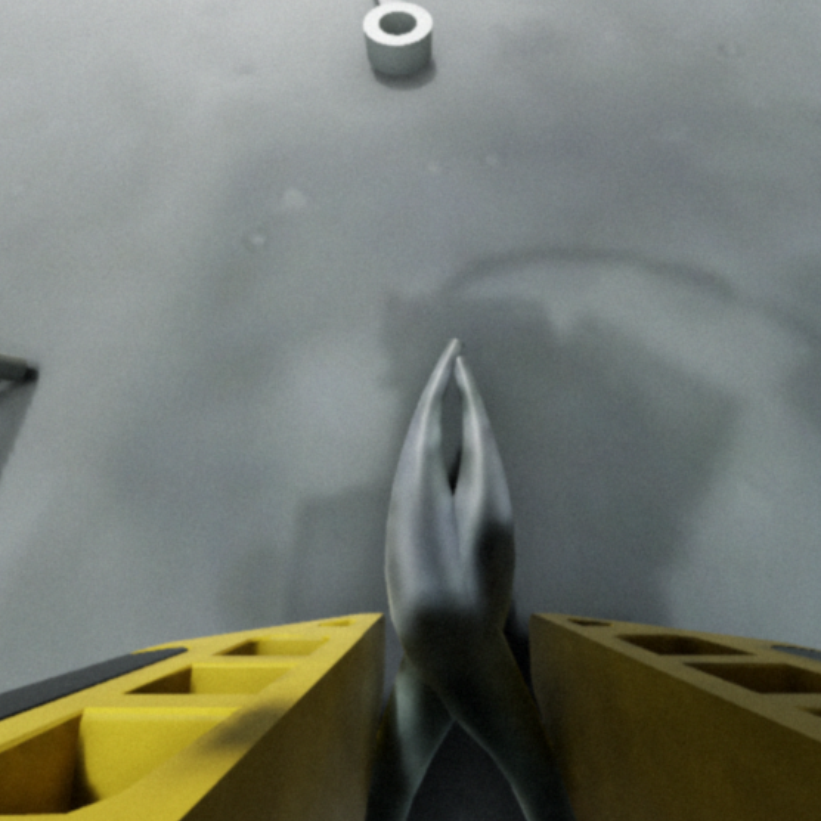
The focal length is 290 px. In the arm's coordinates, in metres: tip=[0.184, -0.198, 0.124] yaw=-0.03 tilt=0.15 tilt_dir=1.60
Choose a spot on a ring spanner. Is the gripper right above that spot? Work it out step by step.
Ring spanner: at (400, 25)
Spot straight below the gripper: (449, 602)
Offset right in the picture ~ -0.017 m
Offset up in the picture ~ 0.246 m
Picture right, in the arm's axes = (cos(yaw), sin(yaw)) = (cos(-0.03), sin(-0.03)) = (1.000, -0.030)
Picture up, in the arm's axes = (-sin(yaw), cos(yaw)) = (0.030, 1.000)
Move = offset right * picture right + offset up * picture up = -0.017 * (1.000, -0.030) + 0.246 * (0.030, 1.000) = (-0.010, 0.247) m
Goal = tip + move = (0.184, -0.198) + (-0.010, 0.247) = (0.174, 0.049) m
Distance to move = sqrt((-0.010)**2 + 0.247**2) = 0.247 m
Lined up (within 0.02 m)? 0.247 >= 0.02, so no
